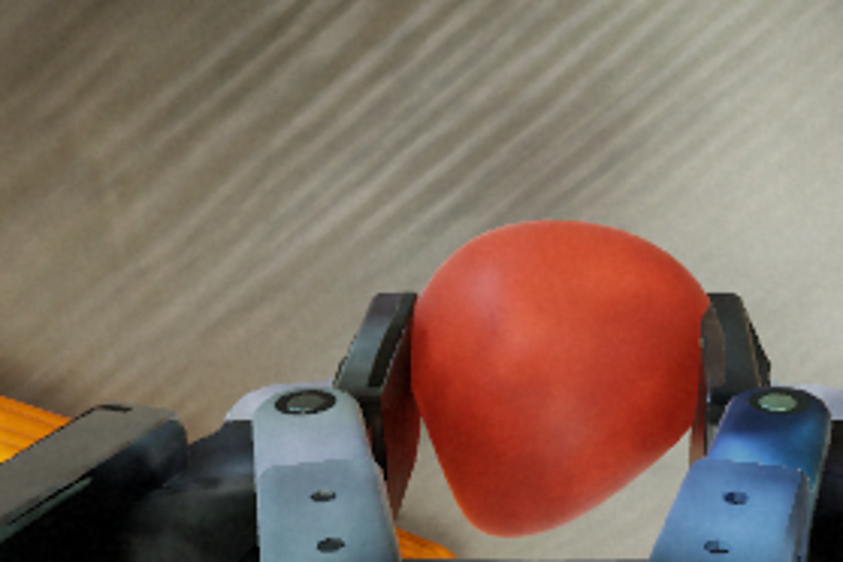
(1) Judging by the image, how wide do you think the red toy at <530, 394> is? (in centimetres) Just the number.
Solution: 3.8
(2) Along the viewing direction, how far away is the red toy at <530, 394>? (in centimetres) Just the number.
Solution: 18.0
